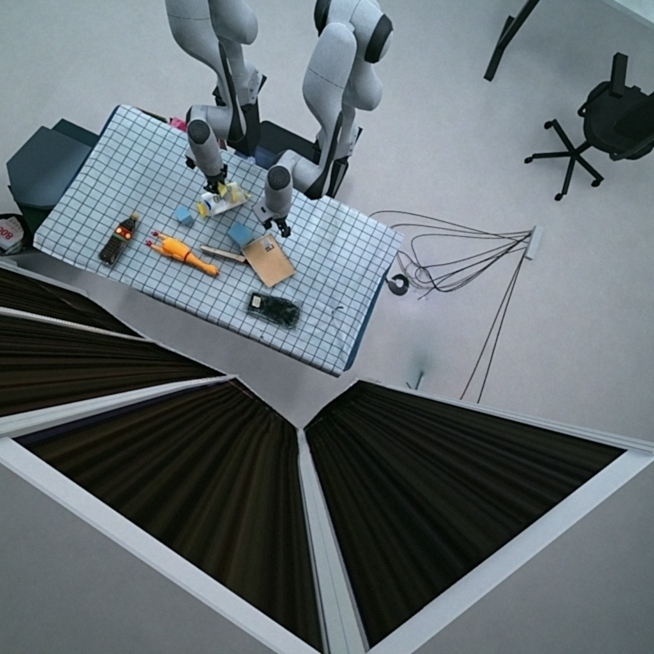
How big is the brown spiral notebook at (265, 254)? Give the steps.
Physical span ≈ 21.0 cm
Opposite edges: (255, 240), (282, 280)
Apparent span = sqrt((282 - 255)^2 + (280 - 240)^2) = 48 px
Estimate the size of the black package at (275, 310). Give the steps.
Physical span ≈ 24.1 cm
Opposite edges: (244, 303), (300, 316)
Apparent span = sqrt((300 - 244)^2 + (316 - 303)^2) = 57 px
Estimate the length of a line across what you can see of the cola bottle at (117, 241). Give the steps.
Physical span ≈ 21.5 cm
Opposite edges: (104, 261), (133, 217)
Apparent span = sqrt((133 - 104)^2 + (261 - 217)^2) = 53 px
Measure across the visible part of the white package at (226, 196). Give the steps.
Physical span ≈ 20.5 cm
Opposite edges: (197, 208), (243, 190)
Apparent span = sqrt((243 - 197)^2 + (208 - 190)^2) = 49 px
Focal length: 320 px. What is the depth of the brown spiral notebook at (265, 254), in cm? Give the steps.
Depth = focal length * physical span / apparent span = 320 * 21.0 / 48 = 140.0 cm
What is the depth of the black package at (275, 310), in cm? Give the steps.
Depth = focal length * physical span / apparent span = 320 * 24.1 / 57 = 135.3 cm
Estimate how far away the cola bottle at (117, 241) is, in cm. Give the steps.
Depth = focal length * physical span / apparent span = 320 * 21.5 / 53 = 129.8 cm
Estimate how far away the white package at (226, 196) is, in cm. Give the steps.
Depth = focal length * physical span / apparent span = 320 * 20.5 / 49 = 133.9 cm
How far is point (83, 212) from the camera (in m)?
1.326
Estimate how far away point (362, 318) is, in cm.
144.0
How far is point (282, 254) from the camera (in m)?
1.408
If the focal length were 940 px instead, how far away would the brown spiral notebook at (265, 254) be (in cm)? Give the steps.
Depth = focal length * physical span / apparent span = 940 * 21.0 / 48 = 411.2 cm
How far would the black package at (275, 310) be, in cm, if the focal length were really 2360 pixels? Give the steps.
Depth = focal length * physical span / apparent span = 2360 * 24.1 / 57 = 997.8 cm
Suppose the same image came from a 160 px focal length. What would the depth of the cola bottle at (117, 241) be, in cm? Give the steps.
Depth = focal length * physical span / apparent span = 160 * 21.5 / 53 = 64.9 cm
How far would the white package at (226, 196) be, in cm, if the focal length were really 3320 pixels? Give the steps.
Depth = focal length * physical span / apparent span = 3320 * 20.5 / 49 = 1389.0 cm
